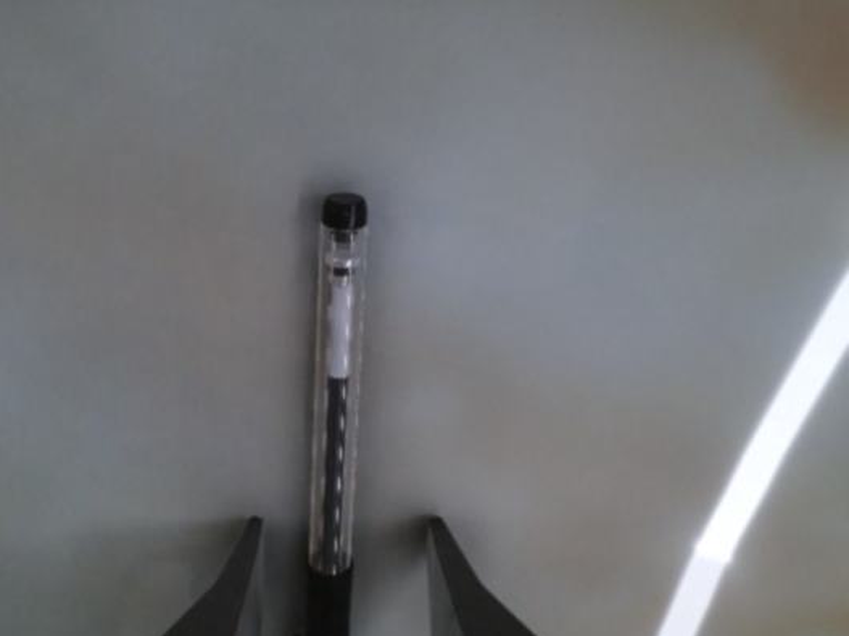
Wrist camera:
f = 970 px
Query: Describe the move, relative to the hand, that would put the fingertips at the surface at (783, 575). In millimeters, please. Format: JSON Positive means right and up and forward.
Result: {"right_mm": 100, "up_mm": -12, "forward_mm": 6}
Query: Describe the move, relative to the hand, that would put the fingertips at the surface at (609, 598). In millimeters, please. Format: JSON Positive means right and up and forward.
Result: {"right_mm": 61, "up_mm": -18, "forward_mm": 5}
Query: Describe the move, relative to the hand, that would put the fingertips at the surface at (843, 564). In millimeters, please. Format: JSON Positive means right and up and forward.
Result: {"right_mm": 114, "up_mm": -9, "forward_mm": 6}
